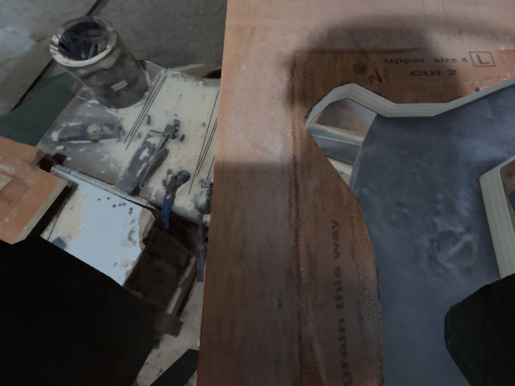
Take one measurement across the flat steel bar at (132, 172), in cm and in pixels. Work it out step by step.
True size ≈ 9.7 cm
Edges: (125, 190), (147, 143)
Size in the image = √((147 - 125)² + (190 - 143)²) = 52 px
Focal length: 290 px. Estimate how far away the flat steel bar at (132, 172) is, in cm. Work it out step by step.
Depth = focal length × true size / size in the image = 290 × 9.7 / 52 = 54.1 cm
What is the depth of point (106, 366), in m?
0.07
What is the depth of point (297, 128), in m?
0.12
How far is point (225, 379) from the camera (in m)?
0.09
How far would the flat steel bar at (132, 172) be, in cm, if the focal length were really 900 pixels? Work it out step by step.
Depth = focal length × true size / size in the image = 900 × 9.7 / 52 = 167.9 cm
